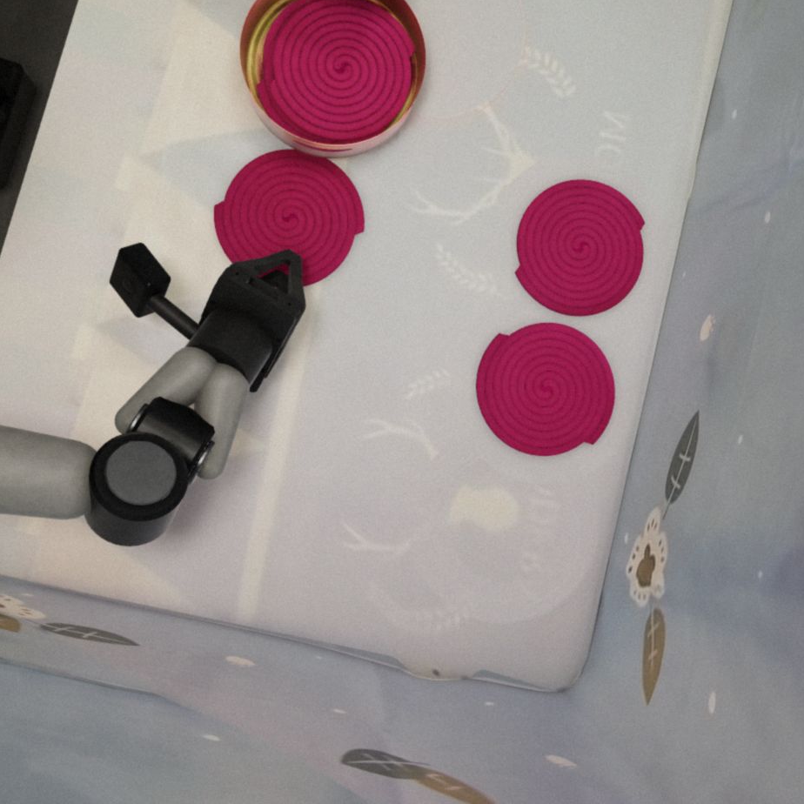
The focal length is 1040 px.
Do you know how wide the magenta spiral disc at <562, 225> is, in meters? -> about 0.12 metres
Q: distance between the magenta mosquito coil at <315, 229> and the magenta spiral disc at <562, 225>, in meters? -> about 0.22 metres
